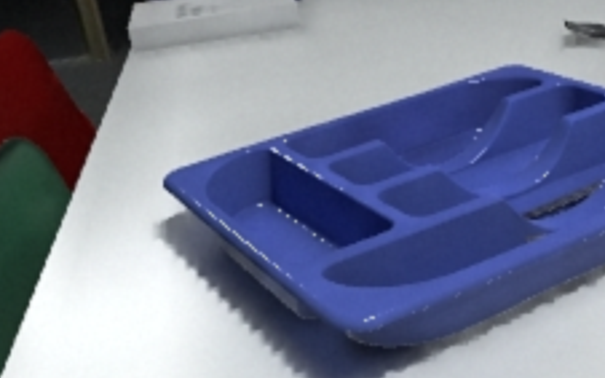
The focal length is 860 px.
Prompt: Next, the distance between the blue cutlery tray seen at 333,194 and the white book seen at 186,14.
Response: 72.5 cm

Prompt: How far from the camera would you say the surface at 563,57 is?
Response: 92.7 cm

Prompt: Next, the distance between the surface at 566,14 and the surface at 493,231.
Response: 64.5 cm

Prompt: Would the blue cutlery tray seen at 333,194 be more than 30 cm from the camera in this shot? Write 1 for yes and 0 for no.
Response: 1

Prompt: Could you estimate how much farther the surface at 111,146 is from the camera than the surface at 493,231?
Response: 33.7 cm

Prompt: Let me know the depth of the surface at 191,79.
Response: 105.7 cm

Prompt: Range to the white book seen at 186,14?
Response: 124.3 cm

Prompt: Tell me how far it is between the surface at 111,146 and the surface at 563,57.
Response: 48.3 cm

